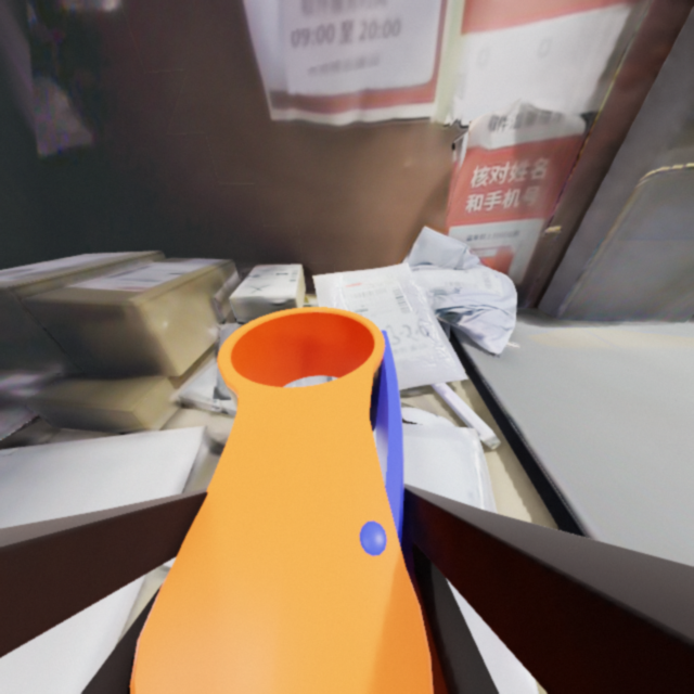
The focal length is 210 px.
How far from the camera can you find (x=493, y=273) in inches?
12.37

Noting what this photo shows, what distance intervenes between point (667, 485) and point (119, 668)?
0.255m

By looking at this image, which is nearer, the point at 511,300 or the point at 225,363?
the point at 225,363

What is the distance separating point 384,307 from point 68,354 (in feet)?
1.038

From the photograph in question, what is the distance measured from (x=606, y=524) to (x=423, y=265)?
32.3 centimetres

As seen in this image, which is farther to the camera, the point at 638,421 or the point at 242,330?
the point at 638,421

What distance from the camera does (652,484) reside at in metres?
0.131

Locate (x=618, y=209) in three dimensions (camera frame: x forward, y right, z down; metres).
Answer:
(0.244, 0.311, -0.157)

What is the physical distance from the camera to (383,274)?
296 mm

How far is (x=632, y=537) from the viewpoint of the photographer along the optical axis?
111 millimetres

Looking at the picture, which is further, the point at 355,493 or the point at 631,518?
the point at 631,518

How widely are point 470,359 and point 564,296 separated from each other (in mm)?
202

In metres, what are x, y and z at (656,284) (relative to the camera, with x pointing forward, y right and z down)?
(0.277, 0.403, -0.081)

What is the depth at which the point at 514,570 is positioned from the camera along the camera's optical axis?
0.021 metres

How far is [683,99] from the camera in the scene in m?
0.196

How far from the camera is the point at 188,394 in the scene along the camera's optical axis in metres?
0.220

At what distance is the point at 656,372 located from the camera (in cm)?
21.7
